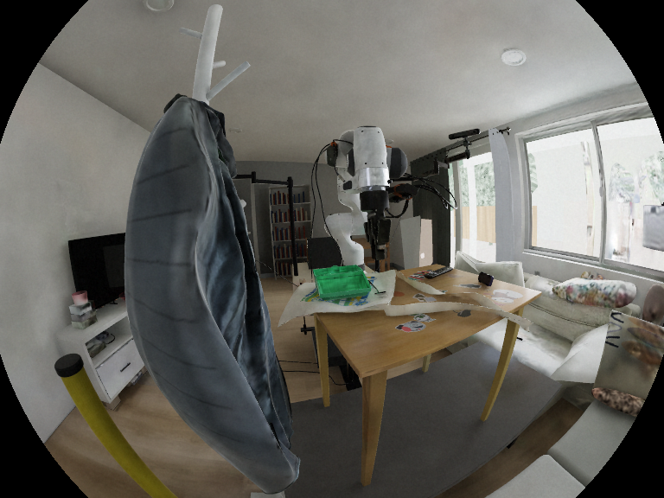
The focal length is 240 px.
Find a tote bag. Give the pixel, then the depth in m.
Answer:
(301, 296), 0.664 m

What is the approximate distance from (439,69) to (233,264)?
6.029ft

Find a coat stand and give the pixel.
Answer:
(203, 94)

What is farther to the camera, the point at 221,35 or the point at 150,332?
the point at 221,35

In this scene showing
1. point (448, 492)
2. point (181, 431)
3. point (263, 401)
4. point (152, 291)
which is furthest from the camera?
point (181, 431)

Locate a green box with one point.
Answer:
(335, 282)

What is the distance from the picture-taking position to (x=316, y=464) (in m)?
0.54

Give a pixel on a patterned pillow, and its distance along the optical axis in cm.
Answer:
(587, 288), 92.3 cm

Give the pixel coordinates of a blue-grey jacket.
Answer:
(169,238)

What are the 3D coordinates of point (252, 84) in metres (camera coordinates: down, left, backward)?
(-1.388, 0.667, -1.616)

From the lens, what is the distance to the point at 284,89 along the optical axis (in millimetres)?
1748

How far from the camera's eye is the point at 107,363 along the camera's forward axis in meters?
1.01

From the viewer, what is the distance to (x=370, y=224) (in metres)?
0.61

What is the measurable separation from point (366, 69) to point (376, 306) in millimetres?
1708

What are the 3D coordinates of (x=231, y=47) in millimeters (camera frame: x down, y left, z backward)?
(-1324, 664, -1089)

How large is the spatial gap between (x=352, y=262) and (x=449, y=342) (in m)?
0.77

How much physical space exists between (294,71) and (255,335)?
1.86m

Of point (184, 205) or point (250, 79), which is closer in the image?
point (184, 205)

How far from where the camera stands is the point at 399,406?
79.2 centimetres

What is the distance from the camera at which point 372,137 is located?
0.55 metres

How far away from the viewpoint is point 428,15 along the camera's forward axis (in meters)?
0.76

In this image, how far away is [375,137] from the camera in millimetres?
555
